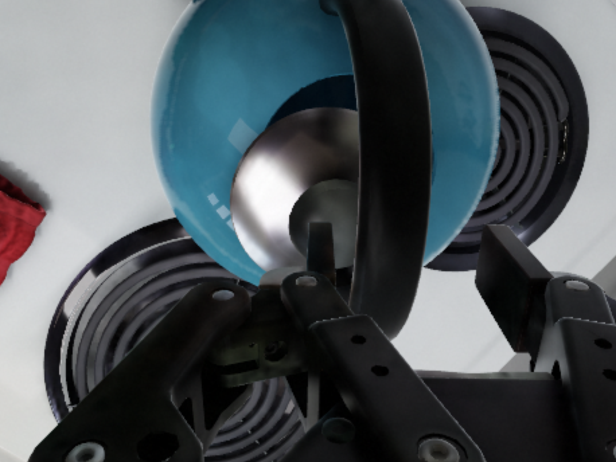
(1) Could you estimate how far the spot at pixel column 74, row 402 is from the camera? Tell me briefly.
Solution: It's about 39.0 cm away.
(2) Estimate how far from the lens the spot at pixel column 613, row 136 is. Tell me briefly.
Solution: The spot at pixel column 613, row 136 sits about 41.5 cm away.
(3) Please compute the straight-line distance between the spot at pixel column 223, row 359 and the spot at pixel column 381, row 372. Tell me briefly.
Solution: I'd say 4.2 cm.
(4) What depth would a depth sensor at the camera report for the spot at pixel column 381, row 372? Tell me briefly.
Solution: Roughly 8.6 cm from the viewpoint.
